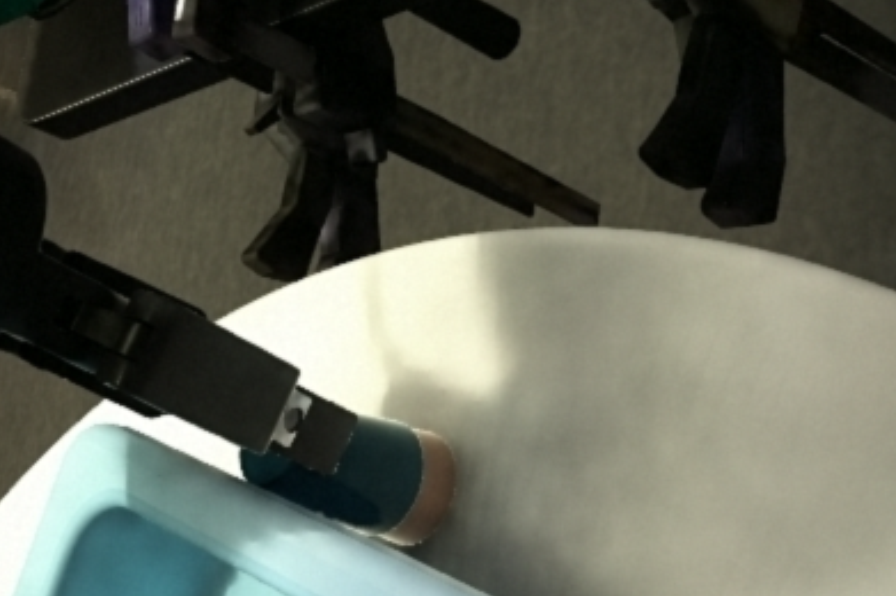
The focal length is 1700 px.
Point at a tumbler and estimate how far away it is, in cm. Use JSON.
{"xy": [422, 526], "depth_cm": 58.7}
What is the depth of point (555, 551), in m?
0.55
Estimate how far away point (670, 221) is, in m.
2.01
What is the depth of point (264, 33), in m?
0.75
